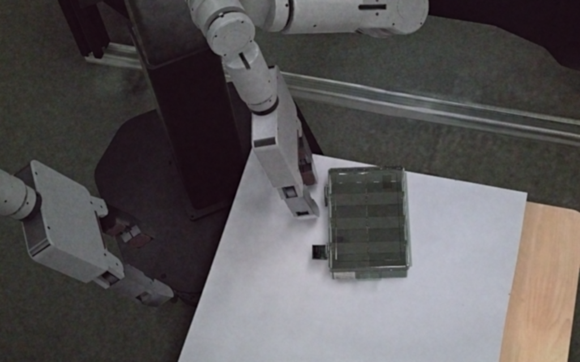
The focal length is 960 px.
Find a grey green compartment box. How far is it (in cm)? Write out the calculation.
Position in the image: (352, 236)
Edges: (358, 166), (362, 281)
Apparent size = sqrt((362 - 358)^2 + (281 - 166)^2) = 115 px
Physical size ≈ 20.2 cm
Depth = focal length * physical size / apparent size = 960 * 20.2 / 115 = 168.6 cm
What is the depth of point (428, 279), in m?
1.599
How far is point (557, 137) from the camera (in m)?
2.494
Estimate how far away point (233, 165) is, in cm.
211.6
